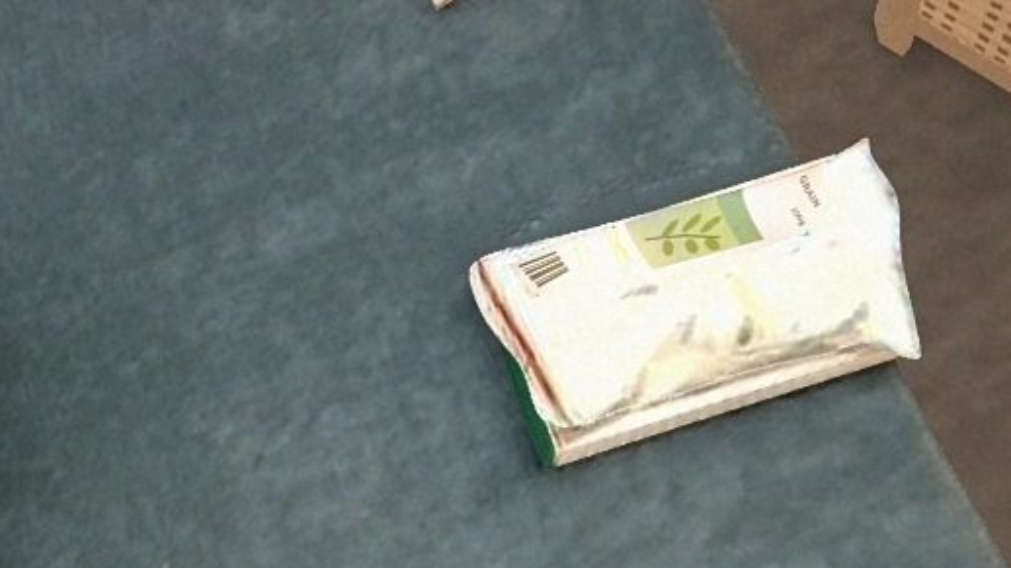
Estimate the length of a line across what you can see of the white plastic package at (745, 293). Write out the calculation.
Physical size ~ 19.8 cm
Opposite edges: (519, 363), (899, 246)
Size in the image = sqrt((899 - 519)**2 + (363 - 246)**2) = 398 px
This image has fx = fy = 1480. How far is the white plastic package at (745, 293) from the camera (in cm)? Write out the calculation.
Depth = focal length * physical size / size in the image = 1480 * 19.8 / 398 = 73.6 cm
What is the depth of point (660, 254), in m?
0.756
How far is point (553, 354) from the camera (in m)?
0.753
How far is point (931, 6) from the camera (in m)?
1.543
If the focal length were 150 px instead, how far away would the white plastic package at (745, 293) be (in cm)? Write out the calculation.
Depth = focal length * physical size / size in the image = 150 * 19.8 / 398 = 7.5 cm
